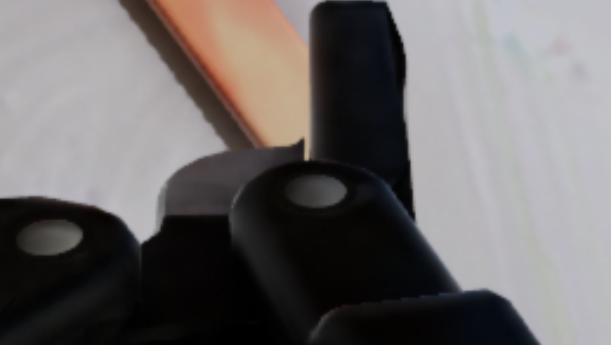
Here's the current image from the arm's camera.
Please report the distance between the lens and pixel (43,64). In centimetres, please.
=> 29.7 centimetres
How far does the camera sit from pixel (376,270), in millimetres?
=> 115 millimetres
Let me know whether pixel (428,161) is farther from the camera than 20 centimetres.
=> yes
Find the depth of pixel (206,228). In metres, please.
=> 0.132 metres
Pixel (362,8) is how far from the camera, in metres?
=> 0.162 metres
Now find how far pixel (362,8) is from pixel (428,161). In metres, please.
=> 0.140 metres
